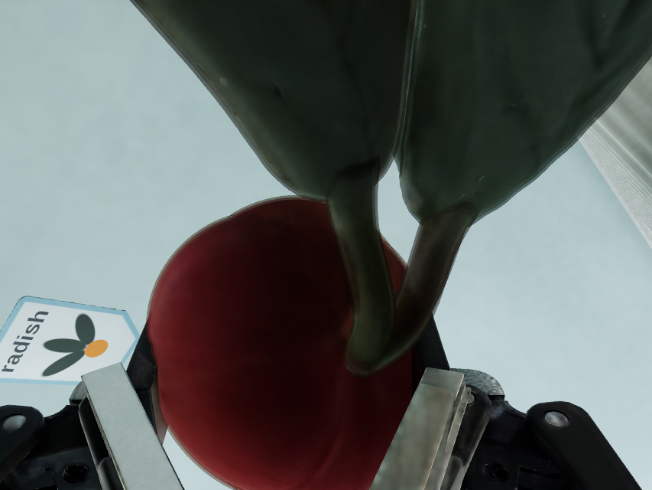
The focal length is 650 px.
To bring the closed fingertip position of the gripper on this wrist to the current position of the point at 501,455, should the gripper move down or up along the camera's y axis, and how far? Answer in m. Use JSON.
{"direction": "down", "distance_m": 0.022}

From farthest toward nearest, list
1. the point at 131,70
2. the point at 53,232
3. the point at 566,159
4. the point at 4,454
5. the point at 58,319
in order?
the point at 53,232
the point at 566,159
the point at 131,70
the point at 58,319
the point at 4,454

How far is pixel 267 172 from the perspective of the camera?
0.29 meters

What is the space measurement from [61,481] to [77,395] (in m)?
0.02

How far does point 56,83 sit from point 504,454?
0.23 meters

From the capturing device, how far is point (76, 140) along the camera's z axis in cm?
28.3

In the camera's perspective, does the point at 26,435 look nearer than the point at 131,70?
Yes

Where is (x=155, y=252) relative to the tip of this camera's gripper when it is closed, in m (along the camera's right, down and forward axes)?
(-0.074, -0.020, 0.124)

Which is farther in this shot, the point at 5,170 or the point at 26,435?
the point at 5,170

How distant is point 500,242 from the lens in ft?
1.04

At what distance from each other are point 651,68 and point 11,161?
256mm

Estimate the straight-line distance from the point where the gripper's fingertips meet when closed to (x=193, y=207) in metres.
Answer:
0.13

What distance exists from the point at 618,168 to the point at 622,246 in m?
0.11

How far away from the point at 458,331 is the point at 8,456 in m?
0.26

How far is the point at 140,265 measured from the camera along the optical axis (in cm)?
32.4

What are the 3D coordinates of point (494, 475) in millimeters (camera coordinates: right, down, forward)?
(37, 51, 146)

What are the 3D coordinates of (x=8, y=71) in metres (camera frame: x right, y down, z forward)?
(-0.131, -0.071, 0.264)

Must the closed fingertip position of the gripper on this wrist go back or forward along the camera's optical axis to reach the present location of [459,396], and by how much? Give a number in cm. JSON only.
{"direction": "back", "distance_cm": 6.0}

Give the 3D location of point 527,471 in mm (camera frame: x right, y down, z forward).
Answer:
(44, 49, 142)

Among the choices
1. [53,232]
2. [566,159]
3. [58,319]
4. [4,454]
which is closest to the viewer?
[4,454]

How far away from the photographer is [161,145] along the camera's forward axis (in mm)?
285

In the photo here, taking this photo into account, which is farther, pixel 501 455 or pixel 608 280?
pixel 608 280

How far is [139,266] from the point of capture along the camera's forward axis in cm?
32.5

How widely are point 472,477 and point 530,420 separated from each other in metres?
0.02

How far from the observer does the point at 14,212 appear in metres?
0.30

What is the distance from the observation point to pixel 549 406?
14.4 cm

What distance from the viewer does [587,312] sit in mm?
344
